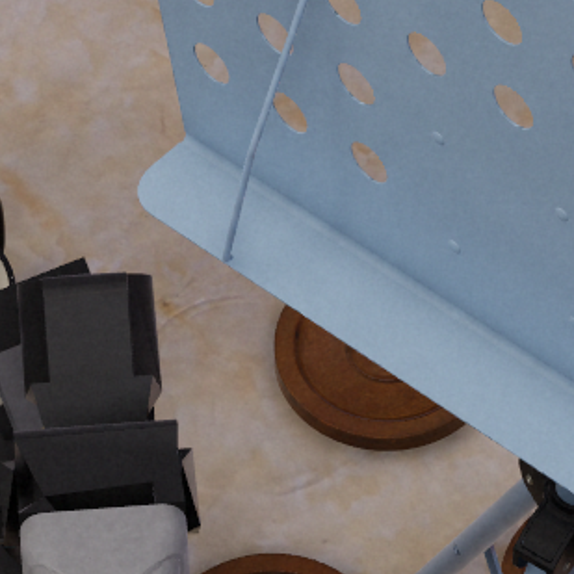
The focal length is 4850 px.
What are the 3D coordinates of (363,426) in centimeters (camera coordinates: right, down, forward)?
(3.7, 6.8, 235.9)

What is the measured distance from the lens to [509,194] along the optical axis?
1781 millimetres

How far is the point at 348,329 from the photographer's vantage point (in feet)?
6.15

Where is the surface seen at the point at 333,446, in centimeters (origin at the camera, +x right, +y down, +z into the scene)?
(2.3, 7.8, 236.7)

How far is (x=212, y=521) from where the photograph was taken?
234.2 centimetres

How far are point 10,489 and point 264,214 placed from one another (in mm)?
151

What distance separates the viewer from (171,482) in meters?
1.92

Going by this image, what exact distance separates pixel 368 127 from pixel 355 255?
8.3 centimetres

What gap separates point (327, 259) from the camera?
6.230 feet

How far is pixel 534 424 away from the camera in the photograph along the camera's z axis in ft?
6.00

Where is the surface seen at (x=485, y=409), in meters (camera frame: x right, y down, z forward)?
(0.075, 0.046, 1.838)

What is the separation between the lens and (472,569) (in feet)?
7.63

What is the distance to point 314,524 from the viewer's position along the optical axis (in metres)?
2.34

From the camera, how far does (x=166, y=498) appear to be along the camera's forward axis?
1.91 metres
